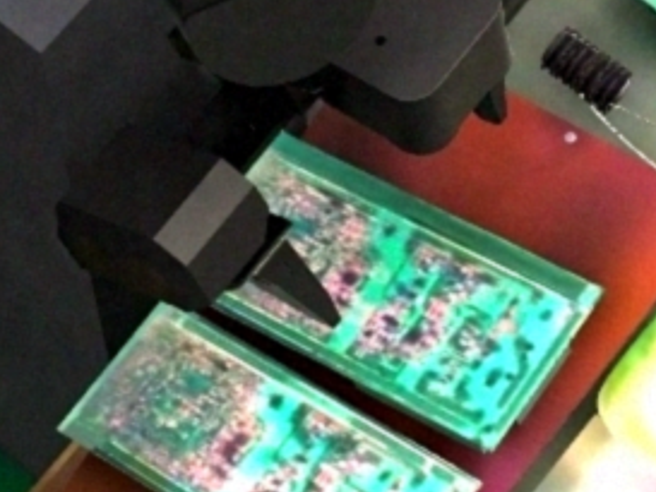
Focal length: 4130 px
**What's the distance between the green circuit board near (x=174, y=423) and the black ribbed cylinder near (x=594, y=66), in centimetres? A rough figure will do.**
21 cm.

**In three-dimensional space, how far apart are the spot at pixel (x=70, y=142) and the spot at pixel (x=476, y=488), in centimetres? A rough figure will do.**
31 cm.

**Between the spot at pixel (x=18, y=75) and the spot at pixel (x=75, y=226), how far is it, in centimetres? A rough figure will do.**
34 cm.

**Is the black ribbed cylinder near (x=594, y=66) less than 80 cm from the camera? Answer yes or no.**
No.

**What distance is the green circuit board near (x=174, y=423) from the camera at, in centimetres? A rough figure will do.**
142 cm.

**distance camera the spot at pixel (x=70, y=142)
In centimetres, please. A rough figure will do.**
162 cm.

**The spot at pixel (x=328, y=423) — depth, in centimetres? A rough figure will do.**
141 cm.

